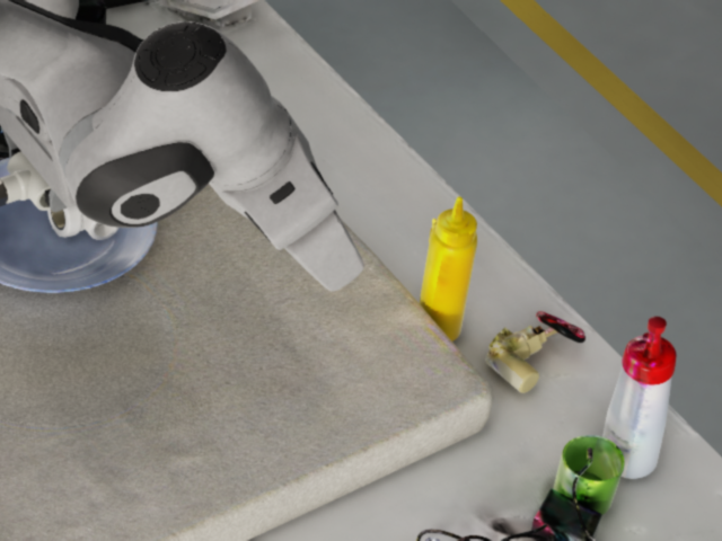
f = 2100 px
Along the camera's viewing axis, the valve located at (x=499, y=357) is 2.06 m out.
Along the camera's viewing axis, the yellow squeeze bottle located at (x=436, y=290) is 2.05 m out.
Along the camera's viewing axis, the spot at (x=208, y=167) is 1.67 m out.
Along the camera's viewing axis, the spot at (x=274, y=351) is 2.00 m out.
Along the camera's viewing axis, the spot at (x=607, y=485) is 1.92 m out.
Along the camera's viewing axis, the spot at (x=82, y=236) is 2.08 m out.
